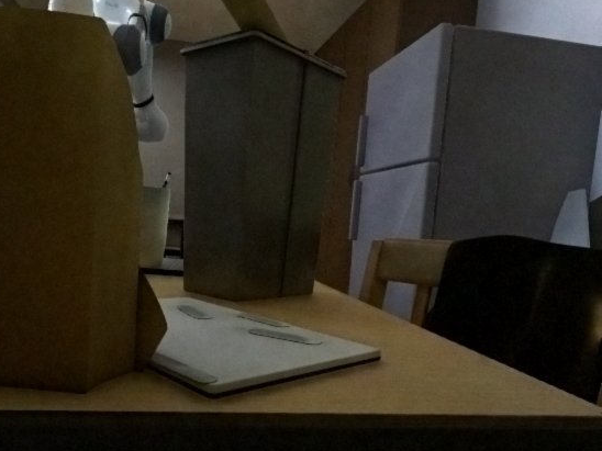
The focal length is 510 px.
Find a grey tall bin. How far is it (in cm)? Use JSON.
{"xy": [265, 191], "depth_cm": 71.5}
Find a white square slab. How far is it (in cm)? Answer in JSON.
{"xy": [244, 350], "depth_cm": 41.1}
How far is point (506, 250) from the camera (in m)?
0.715
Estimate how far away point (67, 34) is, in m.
0.292
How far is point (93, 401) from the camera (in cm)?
30.7
